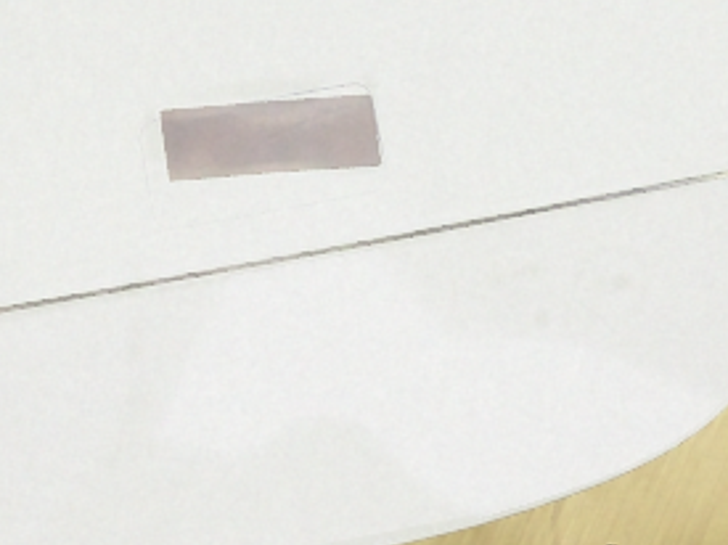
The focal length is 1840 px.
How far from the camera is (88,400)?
0.429 metres

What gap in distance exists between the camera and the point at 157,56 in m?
0.436

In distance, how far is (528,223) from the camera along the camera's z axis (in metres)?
0.432

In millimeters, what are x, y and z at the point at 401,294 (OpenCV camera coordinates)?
(9, 5, 429)

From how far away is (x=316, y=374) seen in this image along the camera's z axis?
0.428 meters

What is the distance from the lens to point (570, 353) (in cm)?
42.9

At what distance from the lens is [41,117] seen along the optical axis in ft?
1.429

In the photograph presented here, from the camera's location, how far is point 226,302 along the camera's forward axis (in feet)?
1.410

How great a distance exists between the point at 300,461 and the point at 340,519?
0.016 m

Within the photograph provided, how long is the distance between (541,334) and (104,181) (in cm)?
10.8

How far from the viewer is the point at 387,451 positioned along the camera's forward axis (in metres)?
0.427

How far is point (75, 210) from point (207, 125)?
3.7cm

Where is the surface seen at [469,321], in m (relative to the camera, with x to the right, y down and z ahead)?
(0.025, 0.011, 0.429)

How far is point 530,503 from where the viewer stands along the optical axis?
0.427 meters

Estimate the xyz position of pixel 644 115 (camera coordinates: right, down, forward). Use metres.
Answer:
(0.067, -0.038, 0.435)
